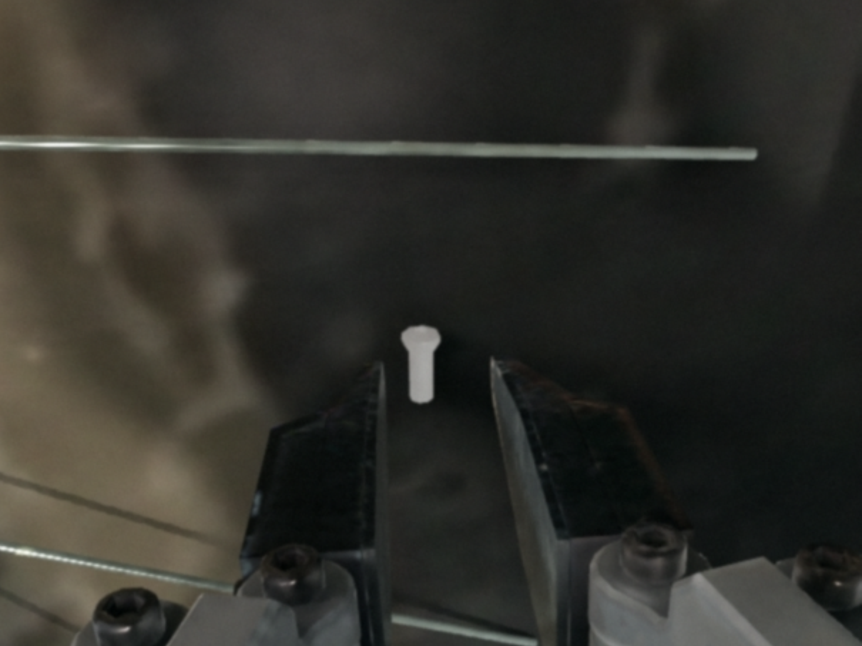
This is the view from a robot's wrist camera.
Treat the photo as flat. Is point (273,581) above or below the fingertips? Below
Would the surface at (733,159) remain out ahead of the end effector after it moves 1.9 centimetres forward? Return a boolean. False
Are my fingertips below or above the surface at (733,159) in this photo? Below
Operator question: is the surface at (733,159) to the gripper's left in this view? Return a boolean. False
